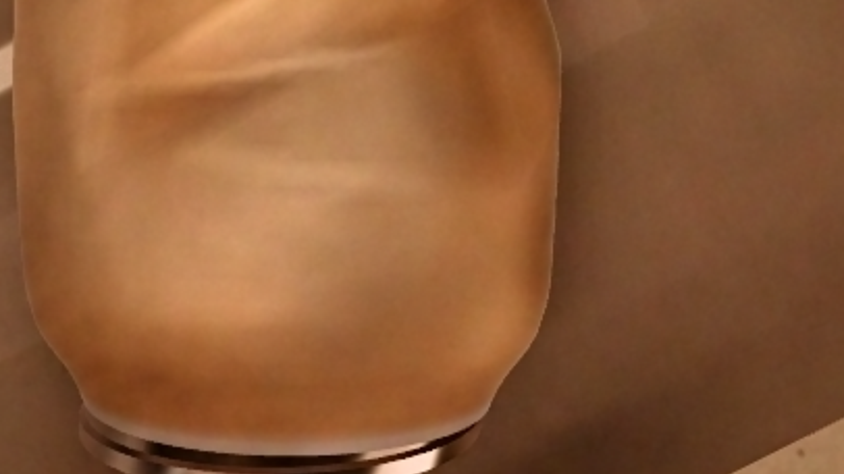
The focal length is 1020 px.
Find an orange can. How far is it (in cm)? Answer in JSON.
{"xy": [350, 254], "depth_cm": 10.6}
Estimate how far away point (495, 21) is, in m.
0.12
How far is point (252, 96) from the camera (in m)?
0.11
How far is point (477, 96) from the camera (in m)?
0.12
